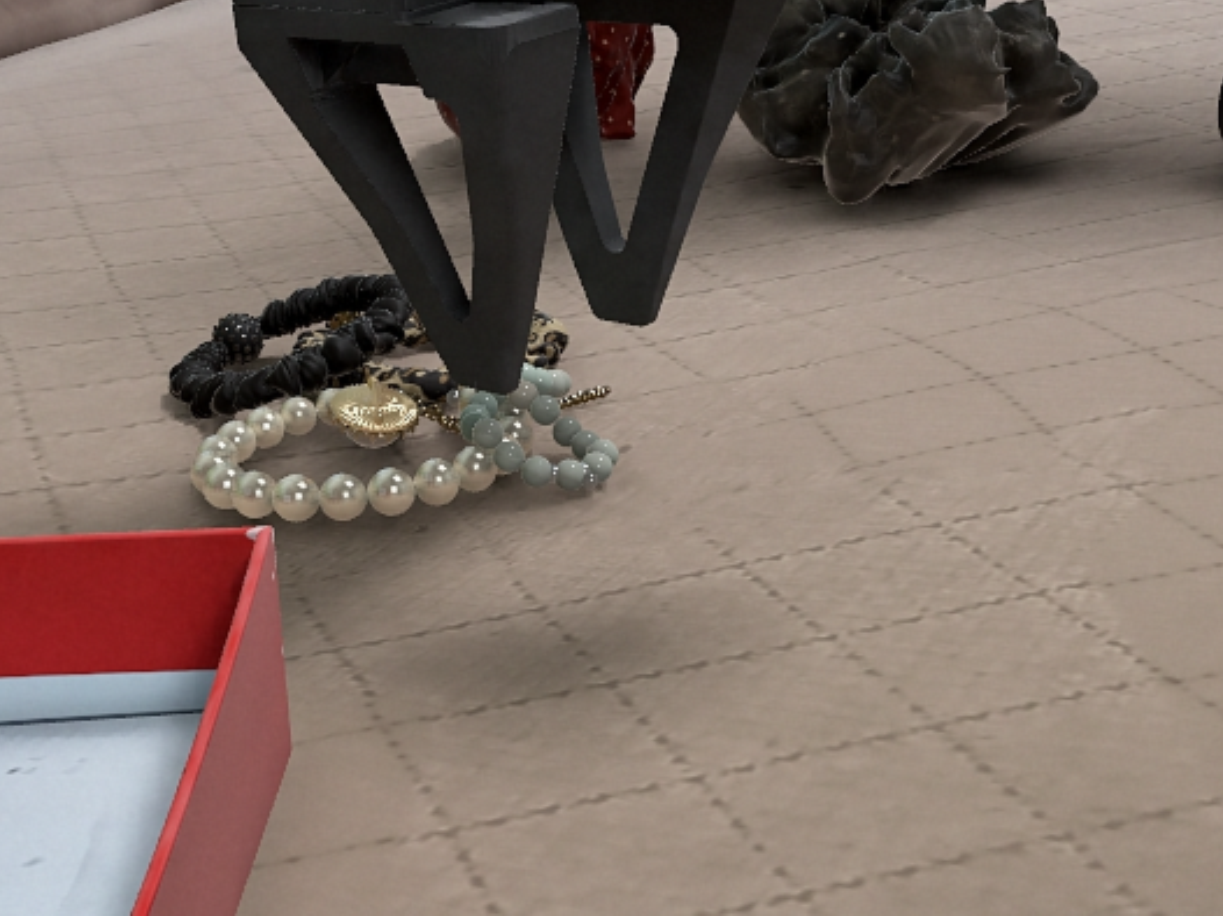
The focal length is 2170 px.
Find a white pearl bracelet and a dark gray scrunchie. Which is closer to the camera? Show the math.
White pearl bracelet: at (287, 498), depth ≈ 41.1 cm
Dark gray scrunchie: at (1000, 82), depth ≈ 56.7 cm
Depths: 41.1 < 56.7
Closer: white pearl bracelet
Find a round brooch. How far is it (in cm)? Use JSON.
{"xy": [394, 412], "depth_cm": 45.0}
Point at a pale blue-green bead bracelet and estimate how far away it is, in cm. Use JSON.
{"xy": [563, 475], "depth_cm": 41.2}
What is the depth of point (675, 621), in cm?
35.2
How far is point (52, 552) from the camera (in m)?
0.311
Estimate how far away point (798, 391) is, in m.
0.457
